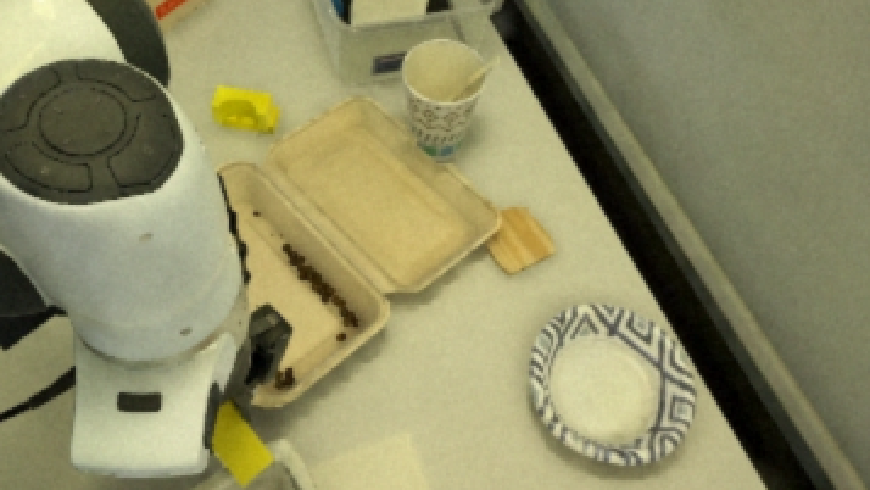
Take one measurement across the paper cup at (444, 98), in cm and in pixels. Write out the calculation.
True span ≈ 13.3 cm
Opposite edges: (444, 39), (444, 160)
Span in the image = 160 - 39 = 121 px
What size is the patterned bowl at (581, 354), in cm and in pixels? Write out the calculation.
True span ≈ 14.9 cm
Opposite edges: (533, 346), (689, 424)
Span in the image = √((689 - 533)² + (424 - 346)²) = 174 px
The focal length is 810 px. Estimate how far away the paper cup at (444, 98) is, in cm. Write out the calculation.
Depth = focal length · true span / span in the image = 810 · 13.3 / 121 = 89.0 cm
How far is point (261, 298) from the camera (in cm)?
78.8
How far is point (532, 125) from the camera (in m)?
0.944
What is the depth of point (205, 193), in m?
0.344
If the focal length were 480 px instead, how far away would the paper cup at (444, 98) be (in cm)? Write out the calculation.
Depth = focal length · true span / span in the image = 480 · 13.3 / 121 = 52.8 cm
